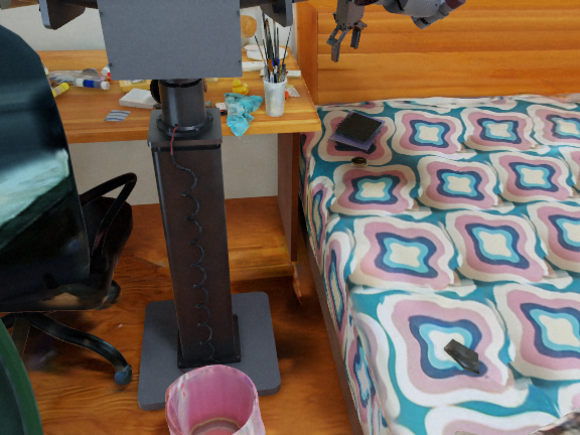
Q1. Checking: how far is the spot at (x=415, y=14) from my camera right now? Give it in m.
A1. 1.38

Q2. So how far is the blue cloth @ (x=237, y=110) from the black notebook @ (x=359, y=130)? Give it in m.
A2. 0.55

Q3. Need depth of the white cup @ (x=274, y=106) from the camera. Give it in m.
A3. 1.63

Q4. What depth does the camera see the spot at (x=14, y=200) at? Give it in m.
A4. 1.26

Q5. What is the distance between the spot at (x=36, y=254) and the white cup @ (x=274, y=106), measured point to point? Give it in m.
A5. 0.74

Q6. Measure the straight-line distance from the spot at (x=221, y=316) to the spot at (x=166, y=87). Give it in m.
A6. 0.71

